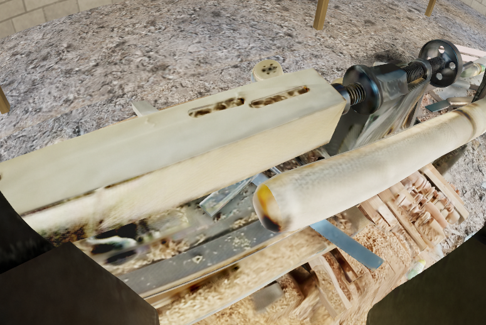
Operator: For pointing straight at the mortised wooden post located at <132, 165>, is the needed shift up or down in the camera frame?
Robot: up
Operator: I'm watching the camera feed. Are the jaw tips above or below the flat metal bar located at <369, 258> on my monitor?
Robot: below
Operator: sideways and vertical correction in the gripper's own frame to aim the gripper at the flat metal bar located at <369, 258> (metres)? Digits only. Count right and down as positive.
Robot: 0.161, 0.119
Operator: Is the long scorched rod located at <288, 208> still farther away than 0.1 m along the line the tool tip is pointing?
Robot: no
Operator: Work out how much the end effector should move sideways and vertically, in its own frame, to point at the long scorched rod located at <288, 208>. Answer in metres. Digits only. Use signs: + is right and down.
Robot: 0.013, -0.022
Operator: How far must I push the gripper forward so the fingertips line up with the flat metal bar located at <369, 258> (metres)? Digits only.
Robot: 0.310
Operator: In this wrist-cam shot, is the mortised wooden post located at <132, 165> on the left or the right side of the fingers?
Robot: left
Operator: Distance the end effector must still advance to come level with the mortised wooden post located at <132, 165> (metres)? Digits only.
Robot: 0.151
